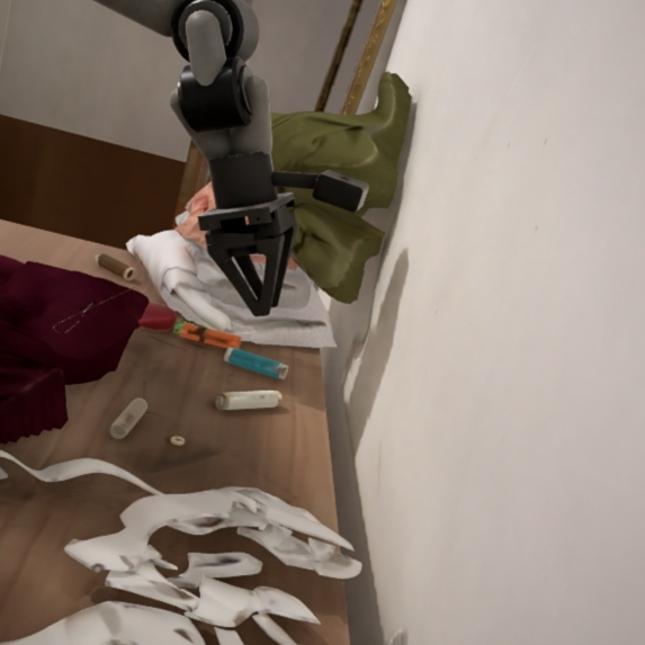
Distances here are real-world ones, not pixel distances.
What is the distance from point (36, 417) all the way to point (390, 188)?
1.419 feet

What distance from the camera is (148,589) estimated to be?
0.481m

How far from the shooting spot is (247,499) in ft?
1.913

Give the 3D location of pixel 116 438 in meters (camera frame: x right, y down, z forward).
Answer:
(-0.149, 0.084, 0.674)

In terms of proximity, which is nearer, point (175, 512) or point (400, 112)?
point (175, 512)

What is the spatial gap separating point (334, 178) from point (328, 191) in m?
0.013

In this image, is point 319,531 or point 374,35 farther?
point 374,35

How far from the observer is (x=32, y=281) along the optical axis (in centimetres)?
77.7

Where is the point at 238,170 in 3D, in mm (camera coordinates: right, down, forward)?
(-73, -132, 804)

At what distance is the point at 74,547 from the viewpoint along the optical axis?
0.500 metres

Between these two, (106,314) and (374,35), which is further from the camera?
(374,35)

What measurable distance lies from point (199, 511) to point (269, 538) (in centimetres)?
4.5

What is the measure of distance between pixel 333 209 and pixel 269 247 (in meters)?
0.160

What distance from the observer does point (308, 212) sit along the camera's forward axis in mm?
939

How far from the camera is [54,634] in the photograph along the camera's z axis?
0.448 m

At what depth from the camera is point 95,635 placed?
1.465ft

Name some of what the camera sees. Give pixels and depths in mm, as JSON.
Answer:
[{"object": "gold framed mirror", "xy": [376, 5], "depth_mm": 1413}, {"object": "white thread spool", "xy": [230, 399], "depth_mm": 767}, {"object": "brown thread spool", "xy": [124, 269], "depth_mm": 1024}, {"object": "tangled white elastic band", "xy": [215, 504], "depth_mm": 567}, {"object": "teal thread spool", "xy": [272, 370], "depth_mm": 865}, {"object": "whitish cylinder", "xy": [139, 405], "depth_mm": 708}]

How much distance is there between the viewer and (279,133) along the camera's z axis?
0.932 metres
